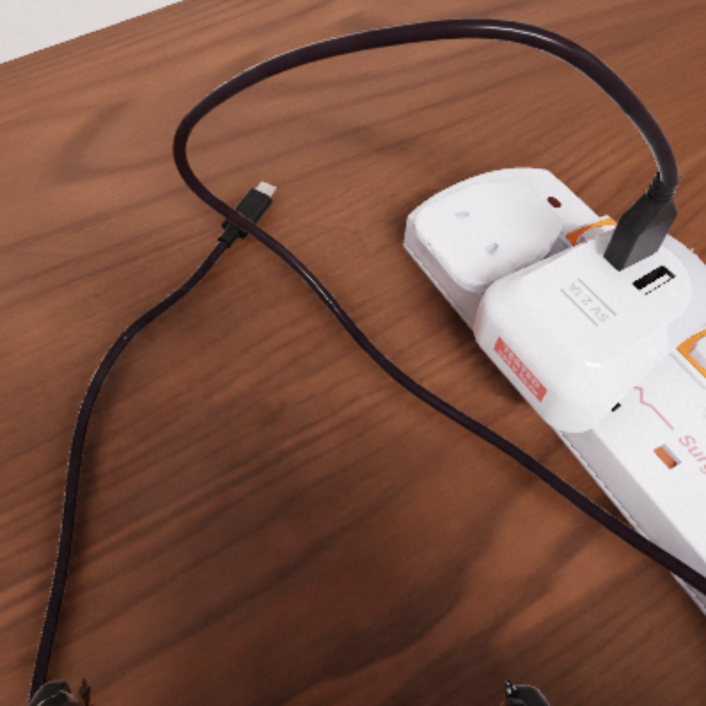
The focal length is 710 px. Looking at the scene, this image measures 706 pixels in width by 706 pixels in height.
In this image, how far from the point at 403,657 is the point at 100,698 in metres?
0.091

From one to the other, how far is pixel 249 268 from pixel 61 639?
0.490ft

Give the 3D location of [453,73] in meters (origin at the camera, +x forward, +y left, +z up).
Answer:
(0.350, -0.049, 0.140)

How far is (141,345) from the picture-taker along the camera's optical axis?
0.272 m

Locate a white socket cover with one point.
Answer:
(499, 227)

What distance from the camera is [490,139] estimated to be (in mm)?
329

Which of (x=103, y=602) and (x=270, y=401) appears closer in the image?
(x=103, y=602)

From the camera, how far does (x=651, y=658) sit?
8.97 inches

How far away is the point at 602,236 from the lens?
229 millimetres

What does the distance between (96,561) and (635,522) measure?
0.174 metres

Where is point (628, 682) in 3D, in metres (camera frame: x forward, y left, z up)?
(0.225, -0.079, -0.094)

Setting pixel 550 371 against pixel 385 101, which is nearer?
pixel 550 371

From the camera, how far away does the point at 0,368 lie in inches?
10.43

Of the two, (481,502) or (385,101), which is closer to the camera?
(481,502)

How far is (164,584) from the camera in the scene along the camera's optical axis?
231mm

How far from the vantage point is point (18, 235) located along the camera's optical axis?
296 millimetres

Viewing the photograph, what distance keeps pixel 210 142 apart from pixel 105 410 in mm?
140

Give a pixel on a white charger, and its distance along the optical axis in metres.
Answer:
(564, 332), 0.212 metres

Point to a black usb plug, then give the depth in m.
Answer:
(657, 215), 0.203 m

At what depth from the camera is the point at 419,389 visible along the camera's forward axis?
0.262 metres
